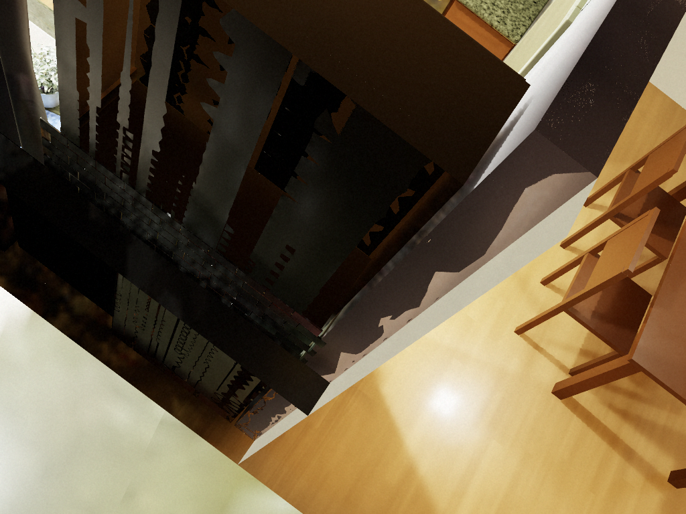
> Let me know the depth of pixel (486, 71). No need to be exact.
1.4 m
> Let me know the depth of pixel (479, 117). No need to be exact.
1.3 m
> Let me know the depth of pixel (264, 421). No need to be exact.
2.9 m
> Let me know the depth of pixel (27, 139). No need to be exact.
2.2 m
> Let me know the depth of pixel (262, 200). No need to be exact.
2.1 m
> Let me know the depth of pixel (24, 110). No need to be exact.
2.1 m
